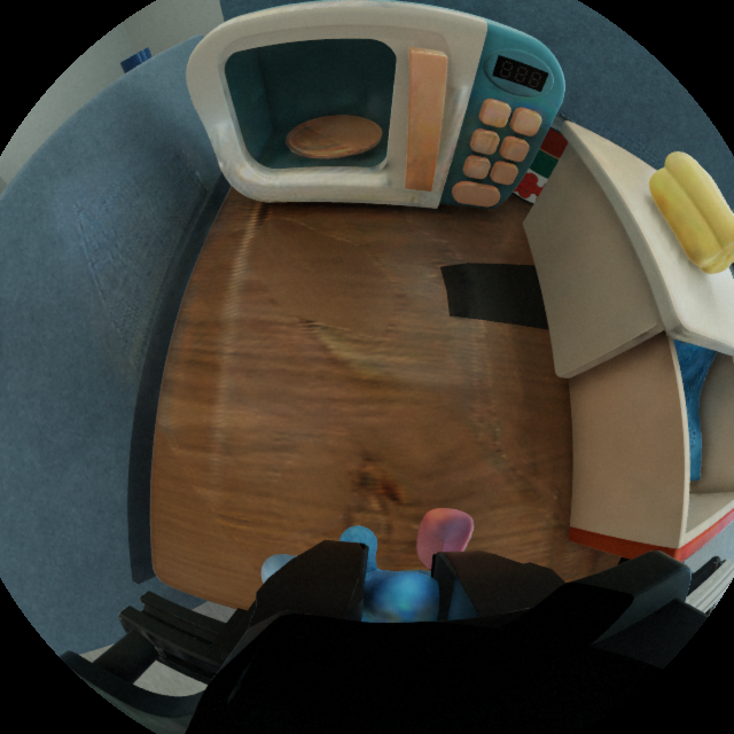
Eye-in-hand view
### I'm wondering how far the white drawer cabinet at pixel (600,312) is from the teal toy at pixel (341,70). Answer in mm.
The distance of the teal toy at pixel (341,70) from the white drawer cabinet at pixel (600,312) is about 189 mm.

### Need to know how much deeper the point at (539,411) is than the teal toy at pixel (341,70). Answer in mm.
Depth-wise, the point at (539,411) exceeds the teal toy at pixel (341,70) by 56 mm.

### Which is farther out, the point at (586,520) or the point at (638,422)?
Comparing how far the point at (586,520) and the point at (638,422) are from the camera, the farther is the point at (586,520).

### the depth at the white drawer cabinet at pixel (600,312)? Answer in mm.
The estimated depth of the white drawer cabinet at pixel (600,312) from the camera is 116 mm.

